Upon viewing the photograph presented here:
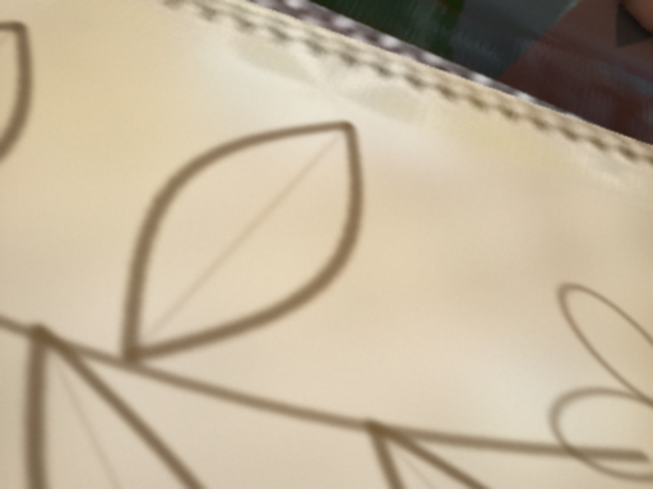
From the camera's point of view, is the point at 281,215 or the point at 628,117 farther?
the point at 628,117

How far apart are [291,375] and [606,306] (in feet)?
0.23

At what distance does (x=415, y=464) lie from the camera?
0.434 ft

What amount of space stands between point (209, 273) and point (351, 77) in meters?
0.07

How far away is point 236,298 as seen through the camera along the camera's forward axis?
0.459 feet

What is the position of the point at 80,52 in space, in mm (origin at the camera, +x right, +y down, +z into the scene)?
(-46, -36, 163)

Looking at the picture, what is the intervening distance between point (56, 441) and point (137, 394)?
1.3 centimetres

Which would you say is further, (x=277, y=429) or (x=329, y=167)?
(x=329, y=167)

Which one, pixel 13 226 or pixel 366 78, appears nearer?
pixel 13 226

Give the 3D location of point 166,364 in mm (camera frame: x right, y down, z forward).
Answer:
(-23, 18, 128)

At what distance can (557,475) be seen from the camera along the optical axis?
0.462ft

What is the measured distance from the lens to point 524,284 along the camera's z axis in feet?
0.55

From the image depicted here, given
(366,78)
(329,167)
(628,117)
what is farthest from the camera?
(628,117)

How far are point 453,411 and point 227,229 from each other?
0.158 ft

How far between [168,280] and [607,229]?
0.10 metres

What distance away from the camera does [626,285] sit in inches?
6.99

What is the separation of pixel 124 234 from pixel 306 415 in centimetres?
4.1

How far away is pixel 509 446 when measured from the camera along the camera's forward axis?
0.462 feet

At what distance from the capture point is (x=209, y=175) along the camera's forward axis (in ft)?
0.51

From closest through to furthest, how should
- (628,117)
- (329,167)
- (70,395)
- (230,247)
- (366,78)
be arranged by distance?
1. (70,395)
2. (230,247)
3. (329,167)
4. (366,78)
5. (628,117)

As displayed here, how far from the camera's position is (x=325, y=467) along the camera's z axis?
0.13 m

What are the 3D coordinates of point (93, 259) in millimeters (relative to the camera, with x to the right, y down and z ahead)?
(-36, 2, 135)

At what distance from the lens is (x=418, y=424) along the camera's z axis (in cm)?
13.7
